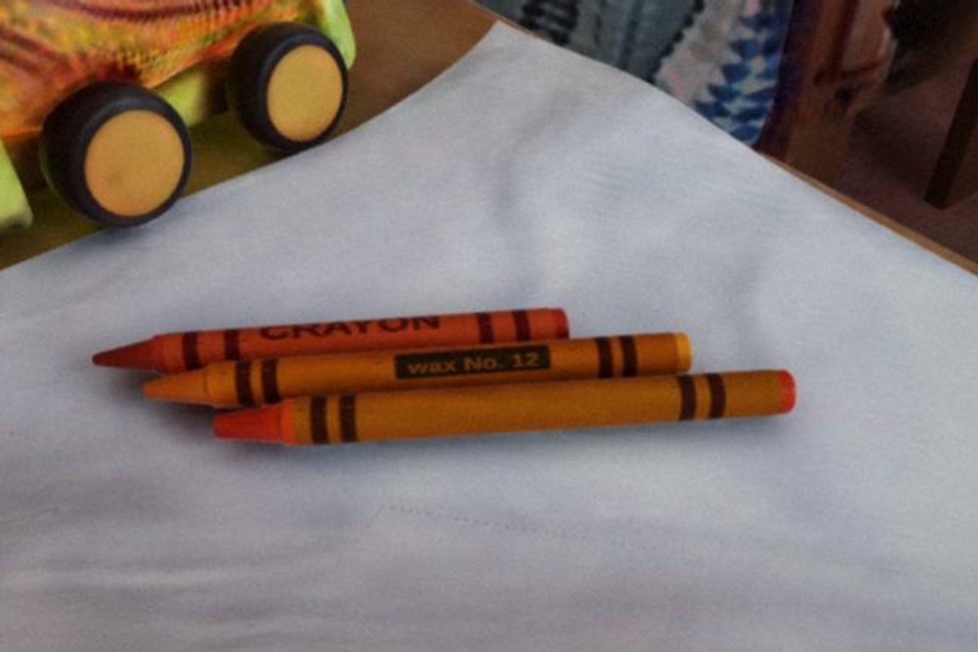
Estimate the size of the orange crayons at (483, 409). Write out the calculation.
True span ≈ 8.8 cm
Edge pixels: (213, 427), (796, 390)
Span in pixels = √((796 − 213)² + (427 − 390)²) = 584 px
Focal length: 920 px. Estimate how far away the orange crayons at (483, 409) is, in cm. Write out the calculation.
Distance from the camera = focal length × true span / span in pixels = 920 × 8.8 / 584 = 13.9 cm
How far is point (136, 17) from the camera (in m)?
0.179
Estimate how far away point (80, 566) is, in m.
0.107
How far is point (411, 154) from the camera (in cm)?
20.7
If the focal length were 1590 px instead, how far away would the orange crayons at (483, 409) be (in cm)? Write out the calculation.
Distance from the camera = focal length × true span / span in pixels = 1590 × 8.8 / 584 = 24.0 cm
